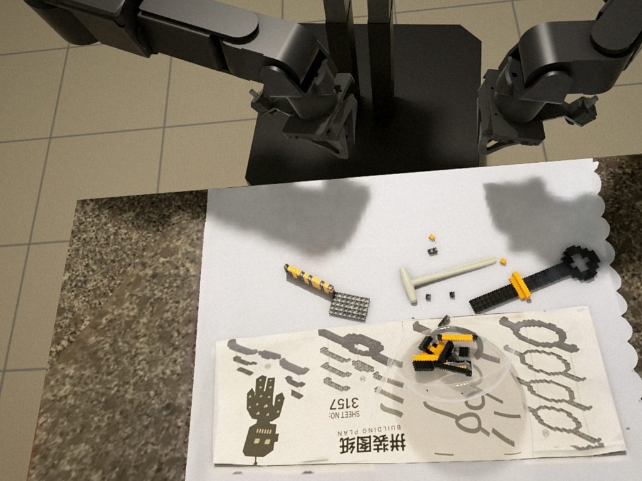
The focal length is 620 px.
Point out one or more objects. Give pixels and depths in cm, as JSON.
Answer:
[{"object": "white scalloped mat", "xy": [246, 293], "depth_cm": 87.6}, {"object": "cream hammer", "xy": [410, 285], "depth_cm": 83.9}]

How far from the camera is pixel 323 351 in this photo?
2.705 ft

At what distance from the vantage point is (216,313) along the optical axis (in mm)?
868

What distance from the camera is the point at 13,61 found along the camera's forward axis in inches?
89.39

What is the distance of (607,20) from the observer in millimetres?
665

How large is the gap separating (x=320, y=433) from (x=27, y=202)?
158.4 centimetres

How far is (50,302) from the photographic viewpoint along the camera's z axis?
1.828m

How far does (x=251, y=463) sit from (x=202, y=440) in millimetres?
72

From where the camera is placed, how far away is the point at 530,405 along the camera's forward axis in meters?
0.765

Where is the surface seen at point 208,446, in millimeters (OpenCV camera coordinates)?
(-145, 265, 791)

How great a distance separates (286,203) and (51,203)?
133.1cm

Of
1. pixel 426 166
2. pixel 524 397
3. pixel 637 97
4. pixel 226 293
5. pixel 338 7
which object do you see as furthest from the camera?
pixel 637 97

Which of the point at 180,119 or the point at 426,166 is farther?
the point at 180,119

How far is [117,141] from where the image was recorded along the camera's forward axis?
205.7 cm

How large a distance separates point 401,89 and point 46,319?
48.09 inches

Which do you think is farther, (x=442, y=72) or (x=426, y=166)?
(x=442, y=72)

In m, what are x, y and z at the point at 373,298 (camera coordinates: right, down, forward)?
(0.072, 0.080, 0.850)

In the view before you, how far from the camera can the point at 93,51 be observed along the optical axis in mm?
2245
